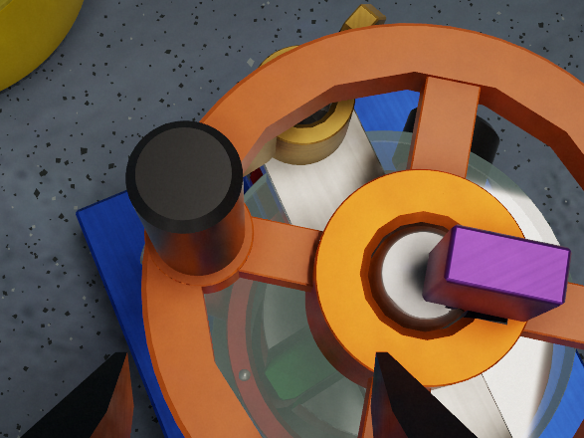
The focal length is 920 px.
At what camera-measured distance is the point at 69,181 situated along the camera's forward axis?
0.995 feet

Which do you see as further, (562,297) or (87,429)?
(562,297)

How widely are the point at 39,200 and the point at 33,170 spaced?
0.035ft

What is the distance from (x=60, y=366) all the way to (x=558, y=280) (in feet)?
0.637

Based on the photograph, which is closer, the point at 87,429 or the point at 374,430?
the point at 87,429

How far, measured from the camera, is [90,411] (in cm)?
10.2

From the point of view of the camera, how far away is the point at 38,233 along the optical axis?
0.980 ft

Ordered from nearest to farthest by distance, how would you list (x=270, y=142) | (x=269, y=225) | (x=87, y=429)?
(x=87, y=429) → (x=269, y=225) → (x=270, y=142)

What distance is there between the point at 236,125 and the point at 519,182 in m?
0.169

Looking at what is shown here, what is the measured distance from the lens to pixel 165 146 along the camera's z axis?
0.408 feet

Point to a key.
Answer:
[483, 280]

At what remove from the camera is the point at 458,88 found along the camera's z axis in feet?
0.552

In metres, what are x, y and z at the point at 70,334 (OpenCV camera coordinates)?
(-0.071, 0.037, 0.292)

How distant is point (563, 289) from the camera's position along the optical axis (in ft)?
0.443

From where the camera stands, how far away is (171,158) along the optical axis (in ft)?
0.407

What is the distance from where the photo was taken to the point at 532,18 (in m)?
0.323

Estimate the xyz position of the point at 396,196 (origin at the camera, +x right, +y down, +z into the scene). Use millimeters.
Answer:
(18, -4, 158)
